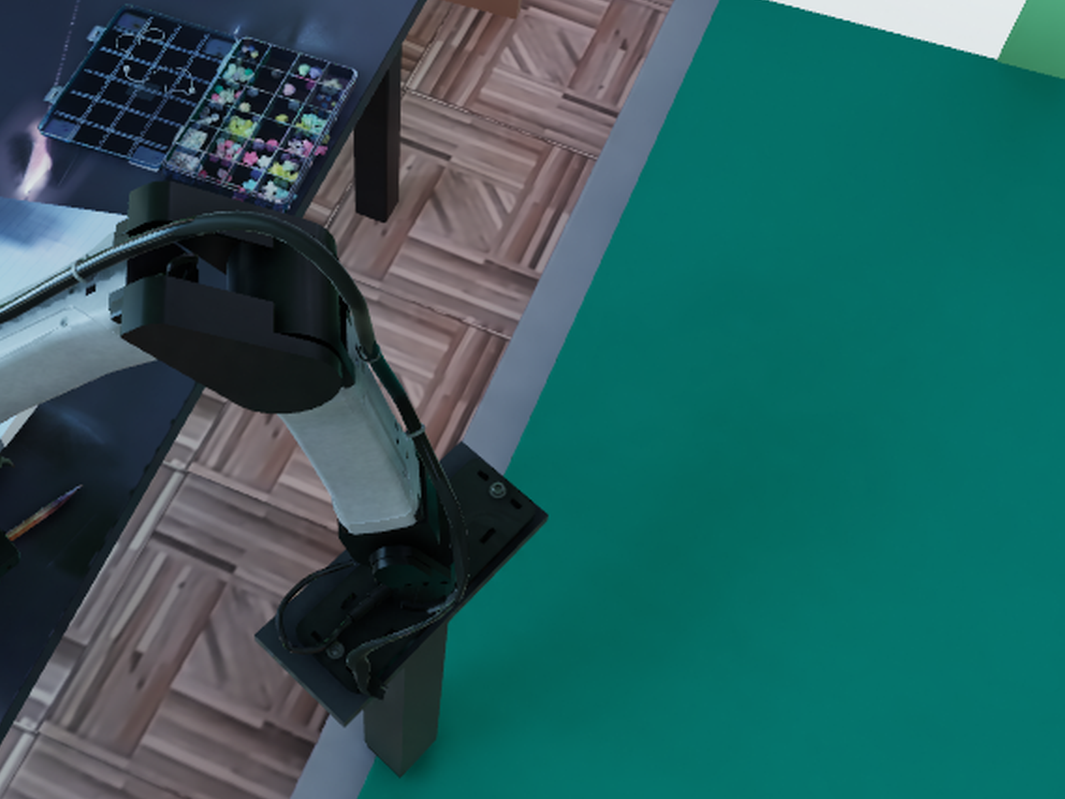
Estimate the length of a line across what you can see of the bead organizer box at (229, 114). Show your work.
Actual span ~ 26.1 cm
Endpoints: (75, 71), (327, 142)
Apparent span = sqrt((327 - 75)**2 + (142 - 71)**2) = 262 px
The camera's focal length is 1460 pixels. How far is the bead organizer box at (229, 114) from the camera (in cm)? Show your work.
Distance = focal length * actual span / apparent span = 1460 * 26.1 / 262 = 145.4 cm
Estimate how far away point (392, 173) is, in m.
1.808
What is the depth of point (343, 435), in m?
0.879
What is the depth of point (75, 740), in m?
1.459
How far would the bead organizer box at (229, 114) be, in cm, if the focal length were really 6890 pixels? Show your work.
Distance = focal length * actual span / apparent span = 6890 * 26.1 / 262 = 686.4 cm
